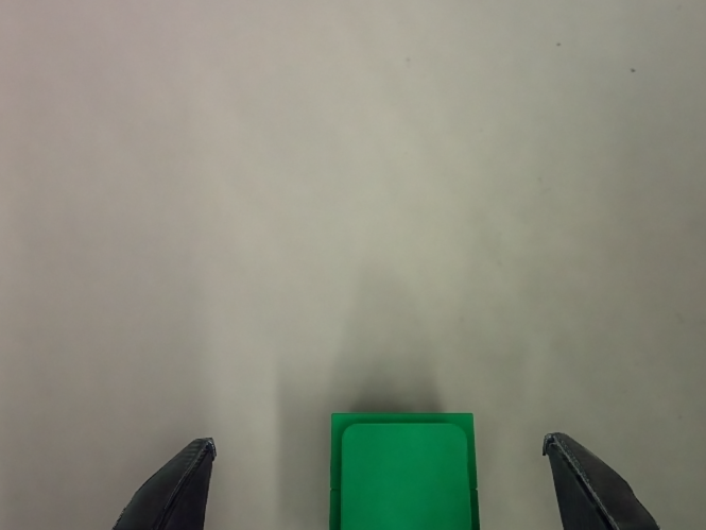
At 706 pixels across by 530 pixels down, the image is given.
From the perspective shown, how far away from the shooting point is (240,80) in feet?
0.664

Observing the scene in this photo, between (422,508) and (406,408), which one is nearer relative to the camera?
(422,508)

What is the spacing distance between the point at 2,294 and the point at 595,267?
18.5cm

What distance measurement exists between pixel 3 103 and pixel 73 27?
0.124 ft

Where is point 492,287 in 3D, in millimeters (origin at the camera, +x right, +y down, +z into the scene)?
(44, 7, 176)

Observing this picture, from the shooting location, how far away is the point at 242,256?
0.180 meters

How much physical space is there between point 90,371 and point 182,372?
27mm

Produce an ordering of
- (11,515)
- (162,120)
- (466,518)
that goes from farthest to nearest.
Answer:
(162,120)
(11,515)
(466,518)

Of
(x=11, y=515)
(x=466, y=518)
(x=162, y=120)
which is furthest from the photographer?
(x=162, y=120)

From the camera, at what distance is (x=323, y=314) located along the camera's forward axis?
0.174 metres

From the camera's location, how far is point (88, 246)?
18.2 centimetres

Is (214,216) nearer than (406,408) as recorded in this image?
No

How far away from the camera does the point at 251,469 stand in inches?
6.28

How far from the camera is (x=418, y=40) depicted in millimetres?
207

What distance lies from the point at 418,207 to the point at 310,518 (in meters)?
0.099

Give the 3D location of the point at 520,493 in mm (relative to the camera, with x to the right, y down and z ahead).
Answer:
(47, 64, 156)

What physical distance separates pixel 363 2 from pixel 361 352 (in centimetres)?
13.2

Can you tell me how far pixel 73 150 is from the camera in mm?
194

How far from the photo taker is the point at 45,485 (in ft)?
0.522

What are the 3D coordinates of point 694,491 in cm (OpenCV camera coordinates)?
(9.6, 6.3, 15.6)

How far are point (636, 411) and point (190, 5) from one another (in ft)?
0.677

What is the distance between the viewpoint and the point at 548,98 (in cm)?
19.8
